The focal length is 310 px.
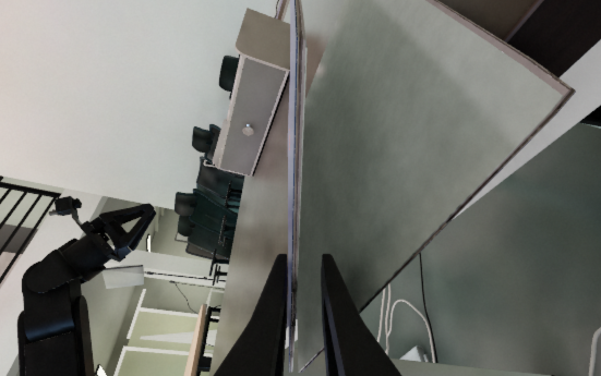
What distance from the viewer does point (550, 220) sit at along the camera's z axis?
30.94 inches

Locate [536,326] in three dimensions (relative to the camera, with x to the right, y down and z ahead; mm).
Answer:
(574, 337, 757)

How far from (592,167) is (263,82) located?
2.579ft

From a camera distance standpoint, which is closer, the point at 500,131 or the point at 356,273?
the point at 500,131

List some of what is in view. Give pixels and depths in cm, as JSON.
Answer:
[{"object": "white drawer box", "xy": [251, 104], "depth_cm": 48.4}, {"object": "thin rectangular slab", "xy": [405, 112], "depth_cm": 11.0}]

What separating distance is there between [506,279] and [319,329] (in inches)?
36.76

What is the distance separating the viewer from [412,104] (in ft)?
0.35

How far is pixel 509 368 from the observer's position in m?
0.79

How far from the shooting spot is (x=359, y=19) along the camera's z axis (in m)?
0.19

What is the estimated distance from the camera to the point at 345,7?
223mm

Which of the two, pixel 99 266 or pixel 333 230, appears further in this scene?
pixel 99 266

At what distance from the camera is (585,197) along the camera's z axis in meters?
0.72

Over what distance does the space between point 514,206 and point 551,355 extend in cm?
37.8

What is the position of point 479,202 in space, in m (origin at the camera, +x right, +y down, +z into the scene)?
(0.580, 0.046, 1.011)

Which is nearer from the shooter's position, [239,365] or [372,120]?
[239,365]

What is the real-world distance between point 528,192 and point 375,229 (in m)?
0.96

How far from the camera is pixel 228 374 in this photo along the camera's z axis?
68mm

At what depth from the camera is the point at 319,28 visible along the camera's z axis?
0.32 meters
